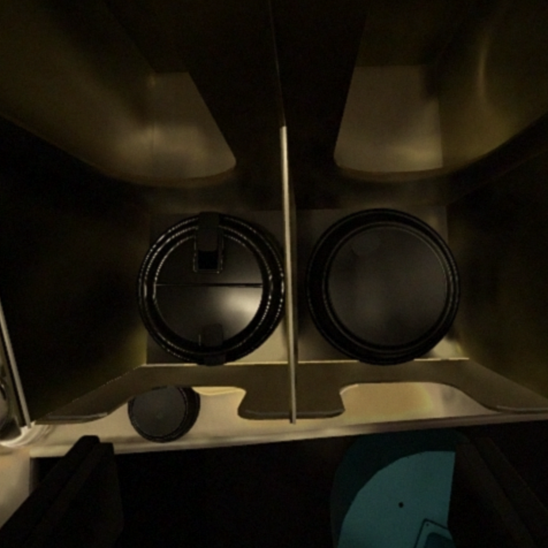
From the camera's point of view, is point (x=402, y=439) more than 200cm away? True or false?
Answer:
False
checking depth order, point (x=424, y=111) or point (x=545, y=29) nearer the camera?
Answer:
Point (x=545, y=29)
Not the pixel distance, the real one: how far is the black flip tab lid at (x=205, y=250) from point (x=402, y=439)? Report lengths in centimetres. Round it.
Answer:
106cm
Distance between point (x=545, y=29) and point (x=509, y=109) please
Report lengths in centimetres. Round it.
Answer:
3cm
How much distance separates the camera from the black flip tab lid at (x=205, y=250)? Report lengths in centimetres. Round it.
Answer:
20cm
